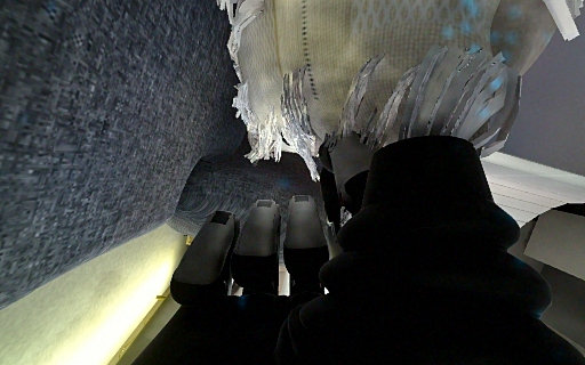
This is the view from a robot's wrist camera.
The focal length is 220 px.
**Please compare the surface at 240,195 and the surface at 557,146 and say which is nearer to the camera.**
The surface at 240,195.

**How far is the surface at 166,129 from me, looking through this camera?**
164 millimeters.

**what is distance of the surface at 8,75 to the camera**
73 millimeters.

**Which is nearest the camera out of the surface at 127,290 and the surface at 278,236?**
The surface at 278,236.

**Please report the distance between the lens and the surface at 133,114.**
127 millimeters.

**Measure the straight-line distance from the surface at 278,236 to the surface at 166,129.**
129 millimeters.

